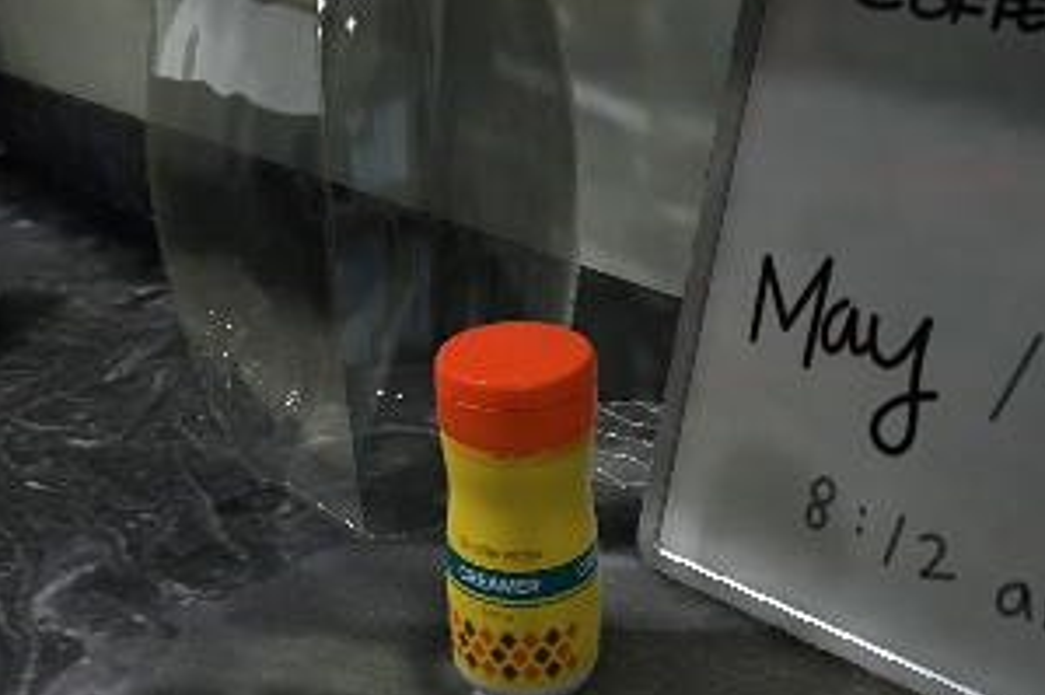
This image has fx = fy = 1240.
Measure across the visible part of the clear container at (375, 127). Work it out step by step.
Physical span ≈ 23.7 cm
Opposite edges: (150, 193), (582, 193)
Span in the image = 582 - 150 = 432 px
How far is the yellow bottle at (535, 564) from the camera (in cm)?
56.4
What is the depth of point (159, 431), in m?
0.855
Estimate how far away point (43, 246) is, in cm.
121.6
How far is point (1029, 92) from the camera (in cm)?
51.4
